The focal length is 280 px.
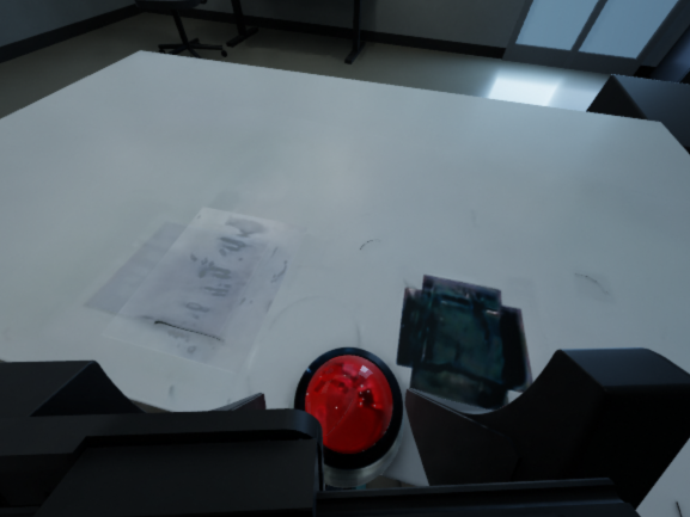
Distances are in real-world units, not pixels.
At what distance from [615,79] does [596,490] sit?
150.3 centimetres

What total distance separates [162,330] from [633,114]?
53.46 inches

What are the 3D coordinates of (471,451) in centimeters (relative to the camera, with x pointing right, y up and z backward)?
(3.7, -5.7, -8.4)

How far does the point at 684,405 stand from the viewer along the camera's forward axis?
1.78 inches

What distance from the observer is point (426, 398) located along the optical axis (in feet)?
0.398

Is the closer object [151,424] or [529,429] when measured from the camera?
[151,424]

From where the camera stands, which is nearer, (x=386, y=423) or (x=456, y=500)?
(x=456, y=500)

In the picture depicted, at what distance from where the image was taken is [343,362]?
0.873 feet

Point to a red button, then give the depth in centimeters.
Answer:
(371,414), 23.7 centimeters

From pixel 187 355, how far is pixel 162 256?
0.161 m

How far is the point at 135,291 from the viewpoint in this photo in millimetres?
365

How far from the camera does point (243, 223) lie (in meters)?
0.440

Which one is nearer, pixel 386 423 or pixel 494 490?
pixel 494 490

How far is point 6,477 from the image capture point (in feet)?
0.127

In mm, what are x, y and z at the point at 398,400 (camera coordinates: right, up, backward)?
(49, -132, -262)

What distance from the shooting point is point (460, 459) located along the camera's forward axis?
0.297ft

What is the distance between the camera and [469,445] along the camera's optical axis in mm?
85

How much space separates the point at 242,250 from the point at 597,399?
41.3cm
